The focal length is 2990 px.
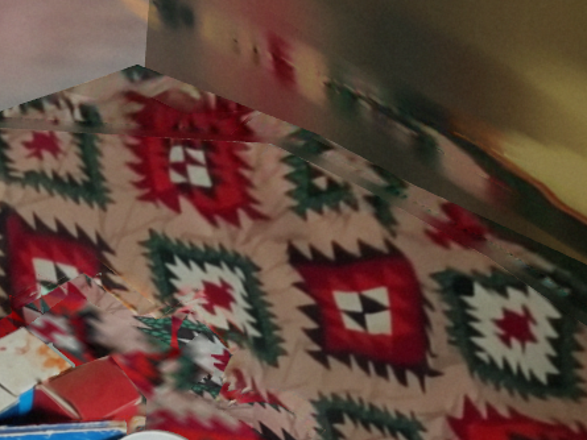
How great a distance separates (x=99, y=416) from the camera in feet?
8.526

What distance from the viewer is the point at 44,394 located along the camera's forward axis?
2.623 metres

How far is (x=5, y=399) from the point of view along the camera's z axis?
2603 mm

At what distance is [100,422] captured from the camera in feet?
8.488

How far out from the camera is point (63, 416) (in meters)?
2.609

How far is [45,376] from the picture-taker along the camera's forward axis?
2.633 m

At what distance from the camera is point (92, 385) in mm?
2629

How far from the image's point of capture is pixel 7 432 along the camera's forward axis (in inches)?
100.93
